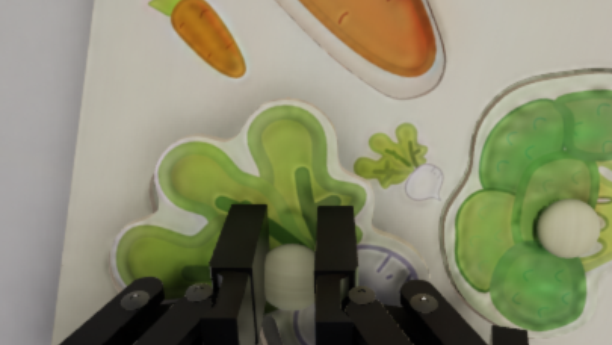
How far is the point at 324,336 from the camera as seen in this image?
0.299 ft

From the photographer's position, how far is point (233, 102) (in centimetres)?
12.9

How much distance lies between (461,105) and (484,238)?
32 mm

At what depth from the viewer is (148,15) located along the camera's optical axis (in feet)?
0.408

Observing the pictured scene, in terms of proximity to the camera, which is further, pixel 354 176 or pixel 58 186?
pixel 58 186

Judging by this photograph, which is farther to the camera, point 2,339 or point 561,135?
point 2,339

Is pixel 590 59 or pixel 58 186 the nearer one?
pixel 590 59

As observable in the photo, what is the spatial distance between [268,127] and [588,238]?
73 millimetres

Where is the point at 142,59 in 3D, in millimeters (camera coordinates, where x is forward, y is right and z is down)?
(127, -35, -25)

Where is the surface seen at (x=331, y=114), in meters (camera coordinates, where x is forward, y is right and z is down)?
(0.128, 0.006, -0.013)

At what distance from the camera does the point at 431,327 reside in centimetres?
8.9

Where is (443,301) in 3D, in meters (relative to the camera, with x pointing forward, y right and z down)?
(0.094, 0.023, 0.021)

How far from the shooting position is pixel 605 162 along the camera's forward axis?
12.7cm

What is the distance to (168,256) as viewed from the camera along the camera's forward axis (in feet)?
0.413

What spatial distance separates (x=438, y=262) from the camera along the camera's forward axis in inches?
5.37

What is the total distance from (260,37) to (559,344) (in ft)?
0.337

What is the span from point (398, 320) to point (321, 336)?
0.54 inches

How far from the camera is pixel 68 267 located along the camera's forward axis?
143 millimetres

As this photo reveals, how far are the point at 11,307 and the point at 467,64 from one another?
5.03 inches

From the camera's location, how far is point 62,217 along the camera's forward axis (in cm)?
14.5

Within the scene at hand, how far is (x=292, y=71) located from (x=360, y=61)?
0.050 feet
